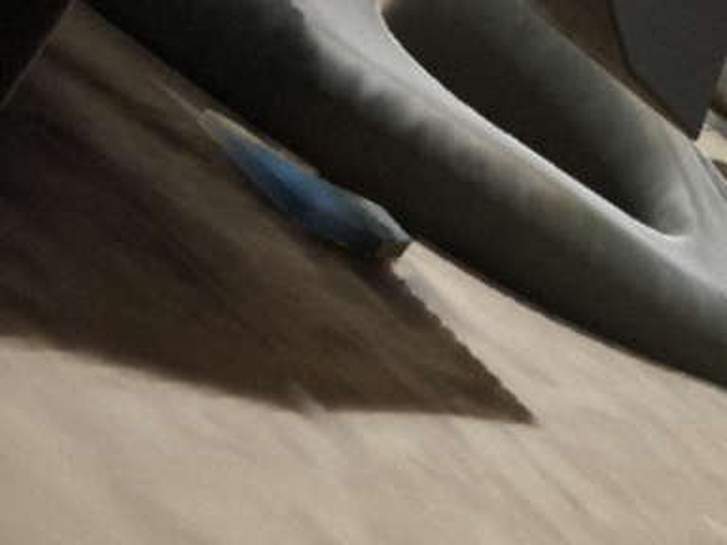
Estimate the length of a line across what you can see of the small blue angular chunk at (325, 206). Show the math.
True size ≈ 5.3 cm
Edge pixels: (219, 145), (404, 252)
Apparent size = sqrt((404 - 219)^2 + (252 - 145)^2) = 214 px
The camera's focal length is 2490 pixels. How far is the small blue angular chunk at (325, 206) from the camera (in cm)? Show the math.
Distance = focal length * true size / apparent size = 2490 * 5.3 / 214 = 61.7 cm
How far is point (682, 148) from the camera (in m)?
0.800
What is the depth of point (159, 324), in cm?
45.0
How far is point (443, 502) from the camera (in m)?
0.466
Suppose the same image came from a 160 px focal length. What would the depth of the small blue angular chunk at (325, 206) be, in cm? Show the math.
Distance = focal length * true size / apparent size = 160 * 5.3 / 214 = 4.0 cm
